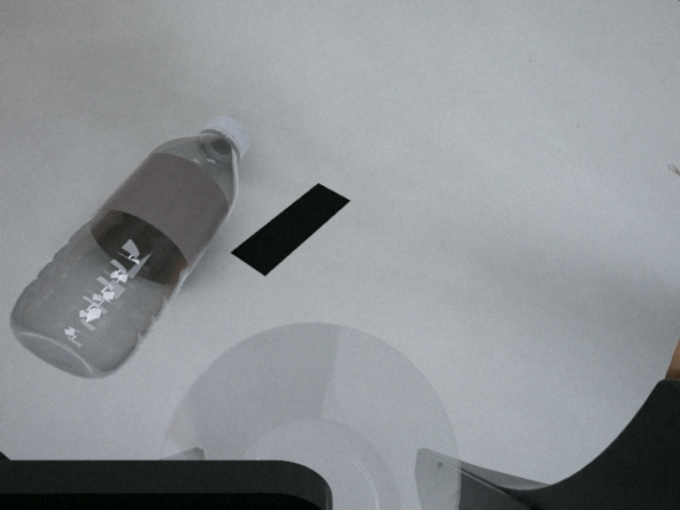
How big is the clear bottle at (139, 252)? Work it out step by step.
Real size ≈ 16.0 cm
Edges: (44, 362), (237, 142)
Apparent size = √((237 − 44)² + (362 − 142)²) = 293 px
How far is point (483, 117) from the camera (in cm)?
40.4
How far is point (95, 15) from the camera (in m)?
0.472
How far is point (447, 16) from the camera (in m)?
0.518
